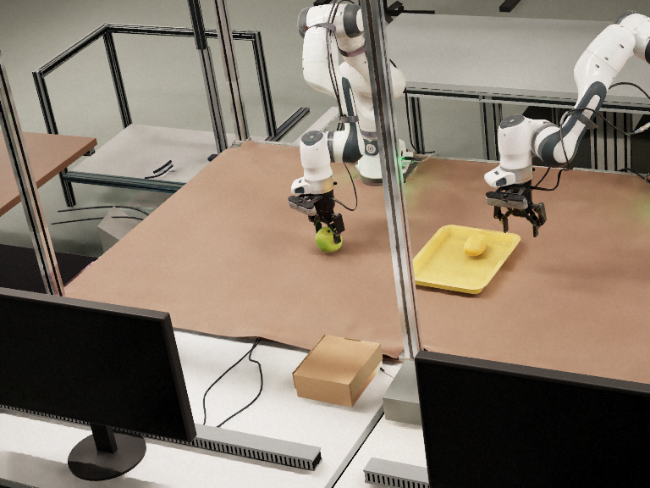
5 feet — is the green apple near (324, 236) closer than that to the camera? Answer yes or no.
No.
How much farther away does the point at (638, 74) sit than the point at (212, 288)?
3.3 feet.
Tell me how far into the scene the yellow potato near (476, 249) sits, measured from the camera.
12.3 feet.
If you measured straight from the yellow potato near (476, 249) to the green apple near (324, 236) with a ruler, what would you get?
1.6 feet.
Does the point at (322, 39) lie beyond 6 feet of the camera? Answer yes or no.
Yes.
